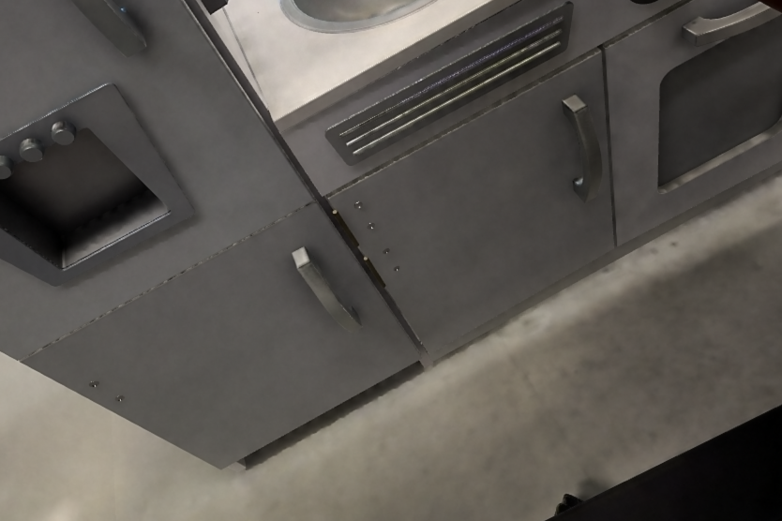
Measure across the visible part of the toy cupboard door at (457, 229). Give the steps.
True span ≈ 22.1 cm
Opposite edges: (374, 276), (607, 148)
Span in the image = √((607 - 374)² + (276 - 148)²) = 266 px
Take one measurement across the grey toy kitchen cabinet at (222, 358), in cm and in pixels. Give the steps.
True span ≈ 25.1 cm
Opposite edges: (119, 415), (369, 277)
Span in the image = √((369 - 119)² + (415 - 277)²) = 286 px
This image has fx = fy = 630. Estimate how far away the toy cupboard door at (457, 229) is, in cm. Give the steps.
Distance from the camera = focal length · true span / span in the image = 630 · 22.1 / 266 = 52.3 cm
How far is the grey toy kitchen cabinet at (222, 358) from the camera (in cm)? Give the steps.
Distance from the camera = focal length · true span / span in the image = 630 · 25.1 / 286 = 55.3 cm
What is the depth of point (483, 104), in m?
0.462
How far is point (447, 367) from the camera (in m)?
0.714
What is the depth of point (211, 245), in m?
0.456
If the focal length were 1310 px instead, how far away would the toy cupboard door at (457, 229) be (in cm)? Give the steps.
Distance from the camera = focal length · true span / span in the image = 1310 · 22.1 / 266 = 108.8 cm
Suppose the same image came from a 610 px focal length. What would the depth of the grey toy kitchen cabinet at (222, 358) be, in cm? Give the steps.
Distance from the camera = focal length · true span / span in the image = 610 · 25.1 / 286 = 53.5 cm
